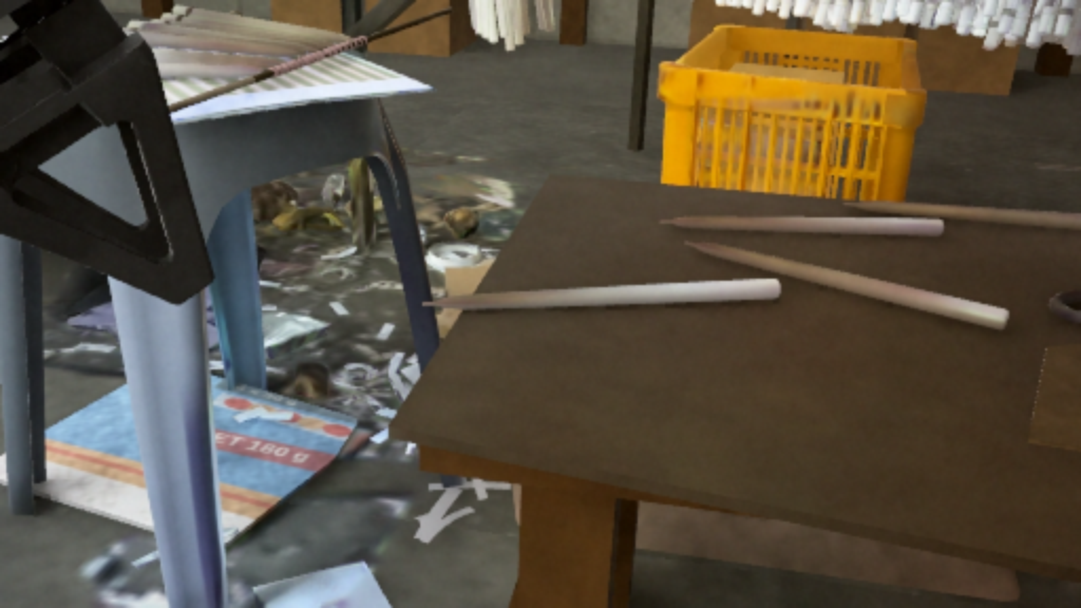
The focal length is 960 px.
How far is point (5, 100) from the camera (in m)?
0.236
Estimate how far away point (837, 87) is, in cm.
113.9
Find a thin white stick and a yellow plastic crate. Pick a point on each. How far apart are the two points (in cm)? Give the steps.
Thin white stick: pixel (752, 288), depth ≈ 55.1 cm
Yellow plastic crate: pixel (879, 182), depth ≈ 116.2 cm
Offset across the image ≈ 32.1 cm
Depth offset = 116.2 − 55.1 = 61.1 cm
Distance = √(offset across the image² + depth offset²) = √(32.1² + 61.1²) = 69.0 cm
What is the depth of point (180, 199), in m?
0.278
